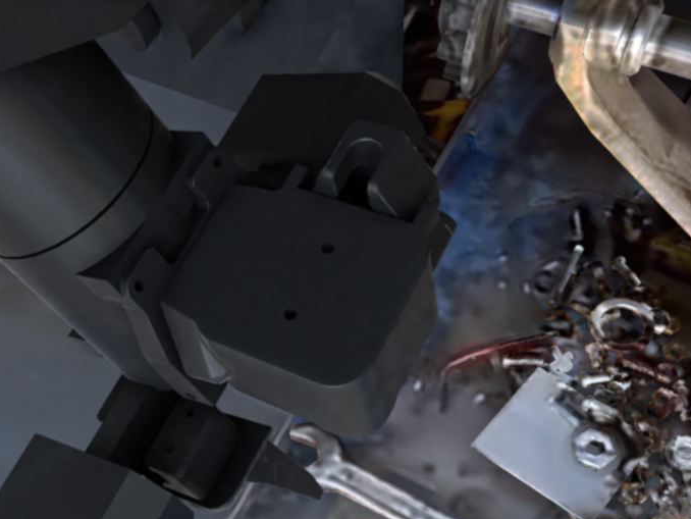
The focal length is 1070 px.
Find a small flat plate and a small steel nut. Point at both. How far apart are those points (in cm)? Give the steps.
Small flat plate: at (550, 422), depth ≈ 37.9 cm
Small steel nut: at (601, 444), depth ≈ 36.7 cm
Gap in the image plane ≈ 1.5 cm
Depth gap = 37.9 - 36.7 = 1.2 cm
Total distance = √(gap in the image plane² + depth gap²) = √(1.5² + 1.2²) = 1.9 cm
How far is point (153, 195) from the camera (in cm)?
26.6
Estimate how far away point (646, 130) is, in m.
0.293
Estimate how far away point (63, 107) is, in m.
0.244
